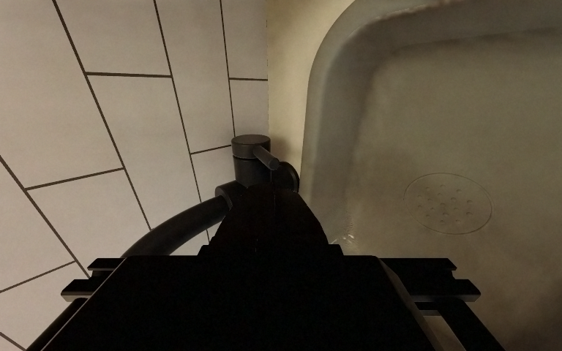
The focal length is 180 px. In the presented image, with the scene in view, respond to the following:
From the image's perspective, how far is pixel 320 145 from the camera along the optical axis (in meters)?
0.13

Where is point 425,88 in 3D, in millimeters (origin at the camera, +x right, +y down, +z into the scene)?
(101, -61, 125)

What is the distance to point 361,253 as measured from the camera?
208 millimetres

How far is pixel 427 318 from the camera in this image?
160mm

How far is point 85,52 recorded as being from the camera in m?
0.08

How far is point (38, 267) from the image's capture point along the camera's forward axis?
97 millimetres

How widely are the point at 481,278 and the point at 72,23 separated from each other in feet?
0.94

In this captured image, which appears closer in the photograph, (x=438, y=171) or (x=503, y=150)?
(x=503, y=150)

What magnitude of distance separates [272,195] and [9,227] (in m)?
0.13

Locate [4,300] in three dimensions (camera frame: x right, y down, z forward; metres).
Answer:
(-0.143, 0.065, 0.093)

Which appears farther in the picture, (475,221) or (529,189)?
(475,221)

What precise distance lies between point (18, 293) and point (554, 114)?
296 mm

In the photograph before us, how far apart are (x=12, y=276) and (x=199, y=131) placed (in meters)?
0.12

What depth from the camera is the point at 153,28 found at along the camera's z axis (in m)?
0.10

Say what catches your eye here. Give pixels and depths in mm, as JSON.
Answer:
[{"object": "tap lever", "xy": [261, 150], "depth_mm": 112}]

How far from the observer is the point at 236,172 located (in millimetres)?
132

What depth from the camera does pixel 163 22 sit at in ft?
0.32

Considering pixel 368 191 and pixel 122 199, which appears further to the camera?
pixel 368 191
